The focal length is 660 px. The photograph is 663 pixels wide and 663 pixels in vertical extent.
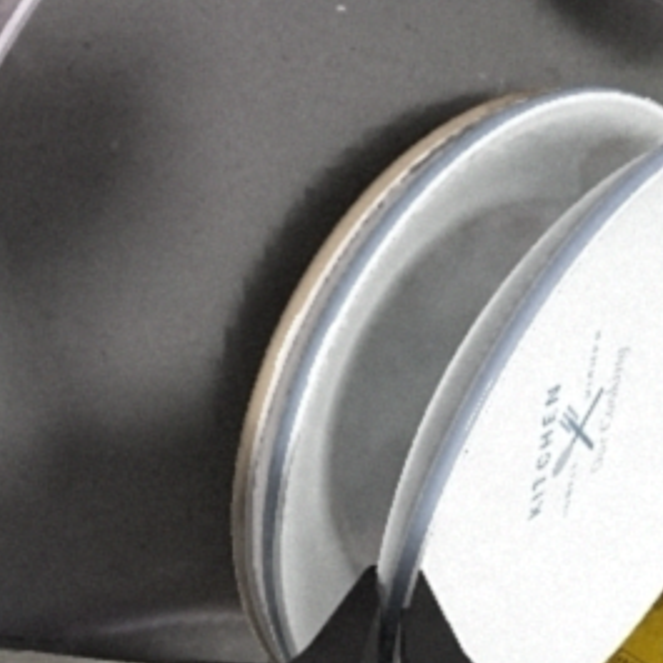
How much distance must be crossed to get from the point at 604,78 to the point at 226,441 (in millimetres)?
167

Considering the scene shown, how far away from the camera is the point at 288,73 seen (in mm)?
142

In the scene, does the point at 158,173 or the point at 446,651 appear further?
the point at 158,173

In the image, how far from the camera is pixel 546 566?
0.178m

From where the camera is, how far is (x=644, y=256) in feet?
0.481

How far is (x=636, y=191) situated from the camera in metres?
0.088

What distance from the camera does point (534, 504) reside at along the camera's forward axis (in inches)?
6.22

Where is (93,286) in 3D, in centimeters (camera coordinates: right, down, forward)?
(-4.9, -1.1, 13.1)

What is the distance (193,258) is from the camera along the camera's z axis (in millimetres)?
142

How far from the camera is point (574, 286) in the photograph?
13.3 cm

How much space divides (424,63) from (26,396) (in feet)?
0.398

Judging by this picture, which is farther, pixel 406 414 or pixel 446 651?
pixel 406 414

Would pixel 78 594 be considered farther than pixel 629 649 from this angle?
No

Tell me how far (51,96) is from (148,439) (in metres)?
0.078

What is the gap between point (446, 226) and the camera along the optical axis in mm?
157

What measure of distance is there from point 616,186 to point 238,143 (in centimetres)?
8.2

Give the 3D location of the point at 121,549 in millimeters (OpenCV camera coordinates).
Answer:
(-52, 50, 149)
